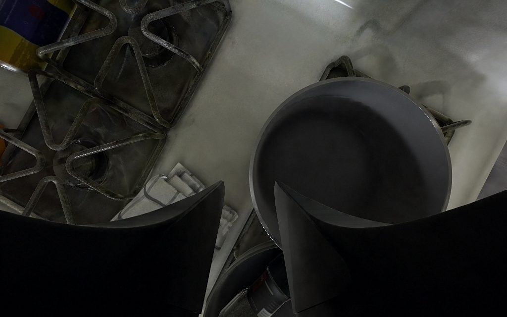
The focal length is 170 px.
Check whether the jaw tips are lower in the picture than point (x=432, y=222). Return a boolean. False.
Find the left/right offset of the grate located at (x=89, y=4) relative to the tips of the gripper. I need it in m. 0.227 m left.
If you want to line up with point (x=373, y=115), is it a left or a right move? Right.
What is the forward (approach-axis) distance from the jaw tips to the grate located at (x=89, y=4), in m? 0.250 m.
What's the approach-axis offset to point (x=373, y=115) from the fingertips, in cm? 9.0 cm.
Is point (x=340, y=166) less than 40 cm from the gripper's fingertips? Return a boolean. True
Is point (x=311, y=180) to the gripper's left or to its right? Right.
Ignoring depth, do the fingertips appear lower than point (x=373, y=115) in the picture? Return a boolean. True.
